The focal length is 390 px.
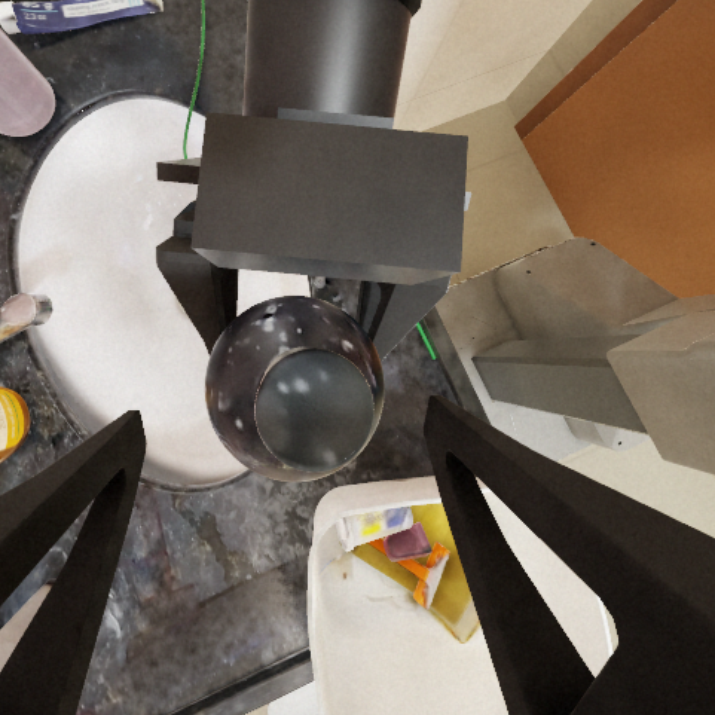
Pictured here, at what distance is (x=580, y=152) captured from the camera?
122.2 centimetres

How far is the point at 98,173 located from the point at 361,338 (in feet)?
1.53

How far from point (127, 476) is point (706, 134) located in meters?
1.30

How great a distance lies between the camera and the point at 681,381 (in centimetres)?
56.3

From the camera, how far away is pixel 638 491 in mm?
1477

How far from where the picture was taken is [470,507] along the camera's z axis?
0.11 m

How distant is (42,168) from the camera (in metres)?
0.33

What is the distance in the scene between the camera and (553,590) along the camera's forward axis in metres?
0.34

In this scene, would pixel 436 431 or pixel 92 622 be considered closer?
pixel 92 622

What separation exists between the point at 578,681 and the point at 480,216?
1.44 metres

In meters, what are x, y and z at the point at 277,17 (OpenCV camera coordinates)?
(-0.025, -0.104, 0.097)

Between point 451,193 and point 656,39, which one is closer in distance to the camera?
point 451,193

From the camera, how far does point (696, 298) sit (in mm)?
894

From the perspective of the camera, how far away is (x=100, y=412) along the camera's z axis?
382 mm

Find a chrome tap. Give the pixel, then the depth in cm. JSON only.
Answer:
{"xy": [31, 311], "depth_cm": 26.4}

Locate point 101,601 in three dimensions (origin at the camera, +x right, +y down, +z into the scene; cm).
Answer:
(-5.8, 5.2, 9.0)

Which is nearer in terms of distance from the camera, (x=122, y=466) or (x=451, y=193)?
(x=451, y=193)

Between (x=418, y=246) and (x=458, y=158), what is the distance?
16 mm
